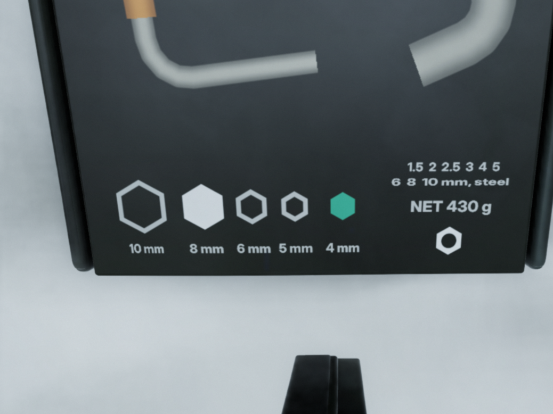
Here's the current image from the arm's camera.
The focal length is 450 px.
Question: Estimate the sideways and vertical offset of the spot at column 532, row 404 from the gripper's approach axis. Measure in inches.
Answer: 2.4 inches to the right, 1.2 inches down.

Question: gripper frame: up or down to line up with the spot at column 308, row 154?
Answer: Up.

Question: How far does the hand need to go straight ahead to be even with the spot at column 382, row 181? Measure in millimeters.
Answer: About 17 millimeters.

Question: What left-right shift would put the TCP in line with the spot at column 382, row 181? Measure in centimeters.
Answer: 1.0 centimeters to the right.

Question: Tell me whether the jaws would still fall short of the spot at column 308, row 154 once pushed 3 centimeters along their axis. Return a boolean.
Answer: False

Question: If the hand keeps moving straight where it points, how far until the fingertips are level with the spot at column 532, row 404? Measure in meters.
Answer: About 0.055 meters.

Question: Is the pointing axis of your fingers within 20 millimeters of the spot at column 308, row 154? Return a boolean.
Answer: False

